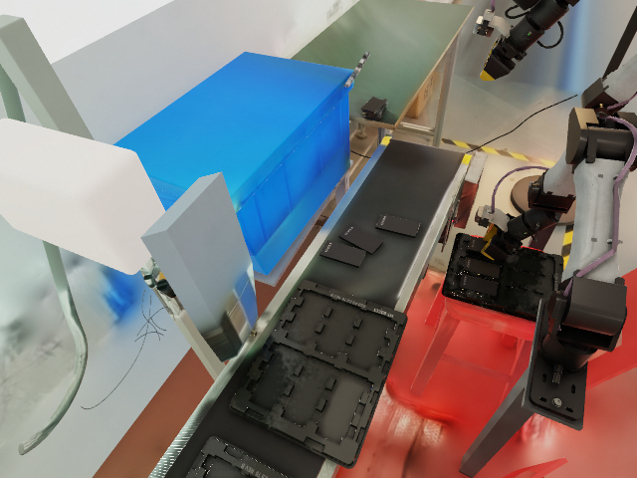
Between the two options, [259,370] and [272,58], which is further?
[272,58]

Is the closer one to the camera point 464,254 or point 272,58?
point 464,254

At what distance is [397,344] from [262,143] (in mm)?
523

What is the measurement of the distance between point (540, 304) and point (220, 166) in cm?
68.4

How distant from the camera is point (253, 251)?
96.2 centimetres

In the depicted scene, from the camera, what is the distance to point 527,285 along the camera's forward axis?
100.8 cm

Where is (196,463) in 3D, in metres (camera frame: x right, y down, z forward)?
(-0.181, 0.333, 0.589)

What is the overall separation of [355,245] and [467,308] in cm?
36.6

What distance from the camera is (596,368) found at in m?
1.082

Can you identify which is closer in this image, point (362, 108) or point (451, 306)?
point (451, 306)

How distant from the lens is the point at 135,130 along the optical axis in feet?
3.222

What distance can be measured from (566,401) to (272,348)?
0.468m

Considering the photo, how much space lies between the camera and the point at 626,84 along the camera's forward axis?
851 millimetres

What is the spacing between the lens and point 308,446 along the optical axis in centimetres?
59.3

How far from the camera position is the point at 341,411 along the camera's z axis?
62.4cm

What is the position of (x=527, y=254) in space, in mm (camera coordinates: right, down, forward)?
(561, 41, 1068)

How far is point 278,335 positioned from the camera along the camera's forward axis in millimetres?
715

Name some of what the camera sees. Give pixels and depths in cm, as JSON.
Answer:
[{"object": "black tray", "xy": [329, 405], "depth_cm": 63.1}, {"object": "red plastic stool", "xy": [466, 310], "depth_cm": 99.5}]
